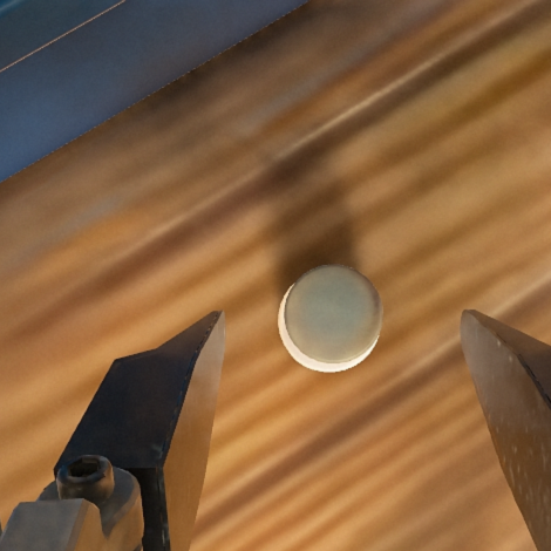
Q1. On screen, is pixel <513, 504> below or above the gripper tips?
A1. Below

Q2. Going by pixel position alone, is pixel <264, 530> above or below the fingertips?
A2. Below

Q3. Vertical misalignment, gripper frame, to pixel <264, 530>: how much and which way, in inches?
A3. Down 2.7 in

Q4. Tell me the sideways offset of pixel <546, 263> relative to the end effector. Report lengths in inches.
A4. Right 2.4 in

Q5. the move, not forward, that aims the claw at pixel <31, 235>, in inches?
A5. Left 3.2 in, then up 0.1 in

